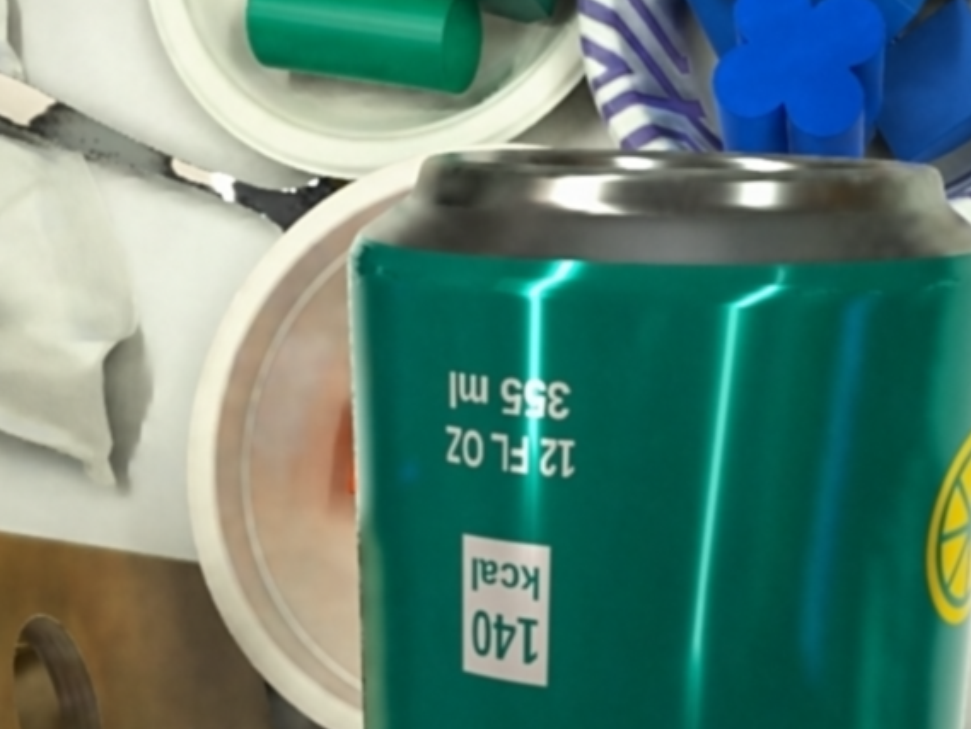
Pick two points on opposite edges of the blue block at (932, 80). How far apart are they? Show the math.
True size ~ 3.2 cm
Edge pixels: (904, 36), (969, 139)
Size in pixels = sqrt((969 - 904)**2 + (139 - 36)**2) = 122 px
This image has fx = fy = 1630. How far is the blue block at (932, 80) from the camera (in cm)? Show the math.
Distance from the camera = focal length * true size / size in pixels = 1630 * 3.2 / 122 = 42.8 cm
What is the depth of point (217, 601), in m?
0.408
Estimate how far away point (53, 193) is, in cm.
48.9
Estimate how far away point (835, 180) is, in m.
0.141
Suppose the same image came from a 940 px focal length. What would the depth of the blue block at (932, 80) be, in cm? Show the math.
Distance from the camera = focal length * true size / size in pixels = 940 * 3.2 / 122 = 24.7 cm
